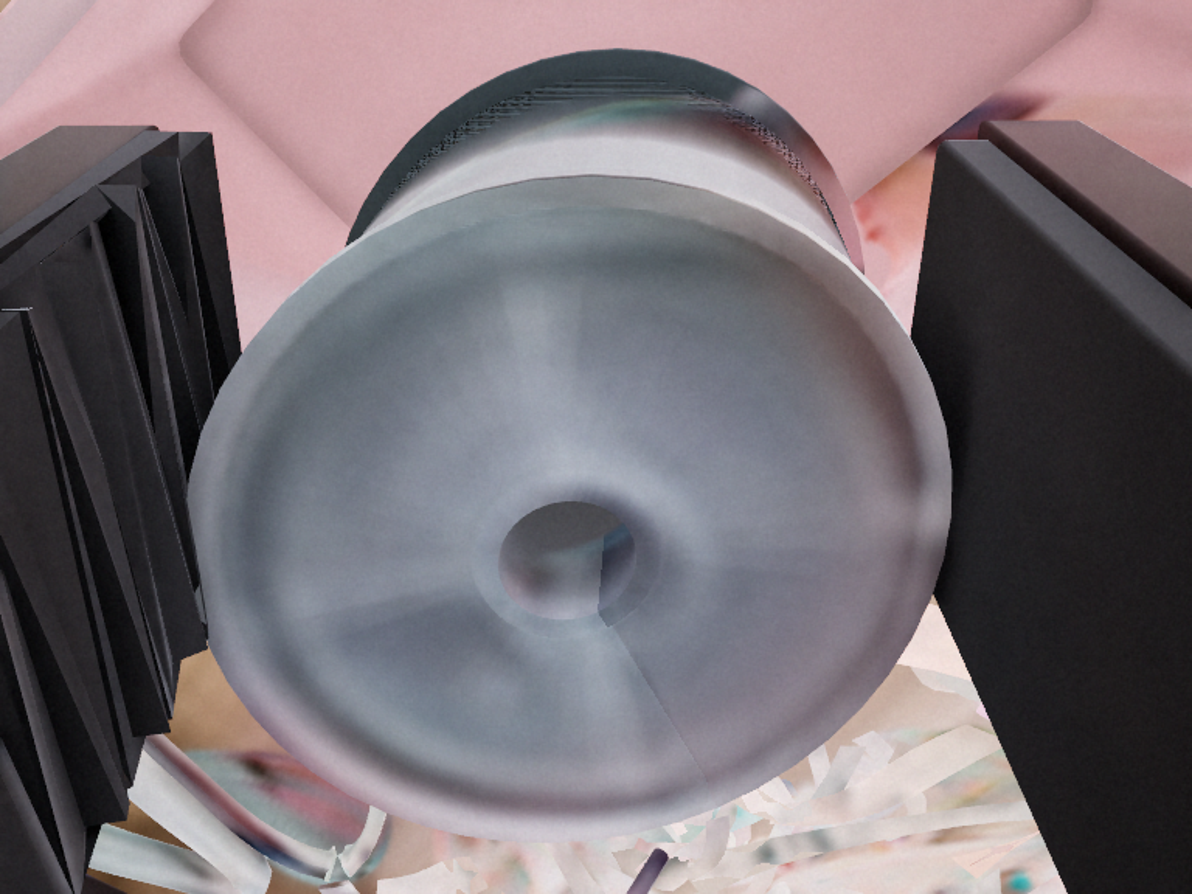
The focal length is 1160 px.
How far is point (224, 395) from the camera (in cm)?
6.7
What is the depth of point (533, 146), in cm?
7.5
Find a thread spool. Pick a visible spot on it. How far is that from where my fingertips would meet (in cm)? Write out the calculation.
Where the fingertips would meet: at (572, 332), depth: about 8.1 cm
Thread spool: at (556, 371), depth: about 6.8 cm
Forward = object depth - fingertip depth = 6.8 - 8.1 = -1.3 cm
Right of the fingertips: about -0.1 cm
Down from the fingertips: about 0.4 cm
Straight-line distance = sqrt(forward^2 + right^2 + down^2) = sqrt((-1.3)^2 + (-0.1)^2 + 0.4^2) = 1.4 cm
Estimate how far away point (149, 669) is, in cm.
6.2
